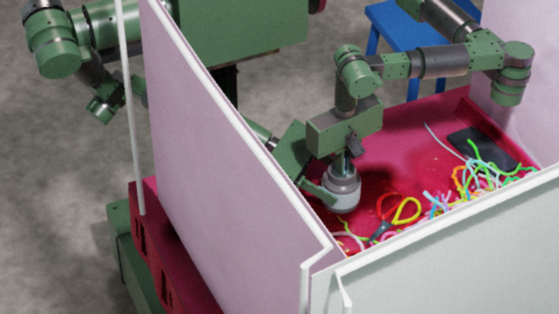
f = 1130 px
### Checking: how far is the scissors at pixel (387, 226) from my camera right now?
7.5ft.

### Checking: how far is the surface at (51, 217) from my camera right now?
10.9ft.

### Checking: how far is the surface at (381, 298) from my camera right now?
5.1ft.

